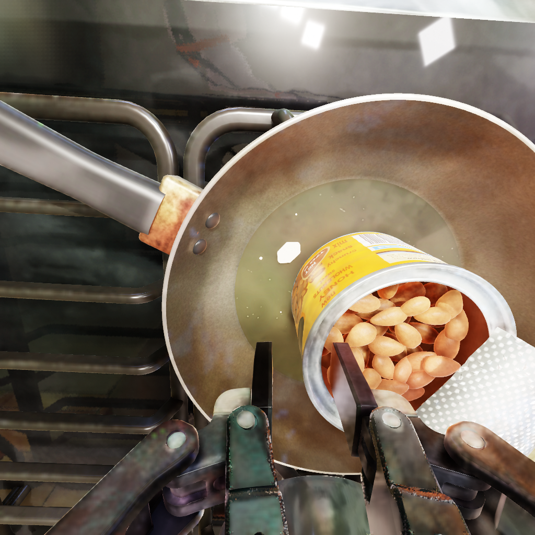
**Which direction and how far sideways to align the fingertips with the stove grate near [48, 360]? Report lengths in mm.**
Left by 168 mm

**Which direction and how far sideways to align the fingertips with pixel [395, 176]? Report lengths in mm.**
Right by 54 mm

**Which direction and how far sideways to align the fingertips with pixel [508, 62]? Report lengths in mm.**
Right by 145 mm

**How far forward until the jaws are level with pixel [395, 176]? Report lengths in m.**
0.051 m

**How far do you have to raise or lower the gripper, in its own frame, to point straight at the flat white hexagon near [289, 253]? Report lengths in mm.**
Up by 35 mm

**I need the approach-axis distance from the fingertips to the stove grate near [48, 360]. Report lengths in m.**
0.058 m

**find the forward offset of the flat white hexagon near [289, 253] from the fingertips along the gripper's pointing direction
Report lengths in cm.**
5.1 cm

